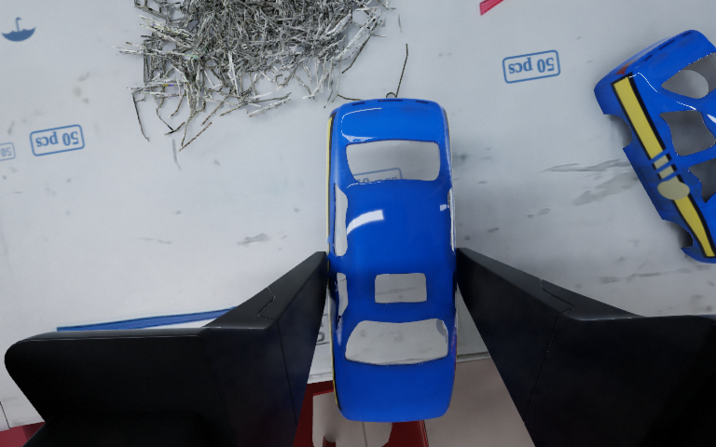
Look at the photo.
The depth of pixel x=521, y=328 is 70 mm.
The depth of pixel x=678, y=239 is 165 mm.
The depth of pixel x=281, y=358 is 61 mm.
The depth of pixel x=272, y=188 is 165 mm.
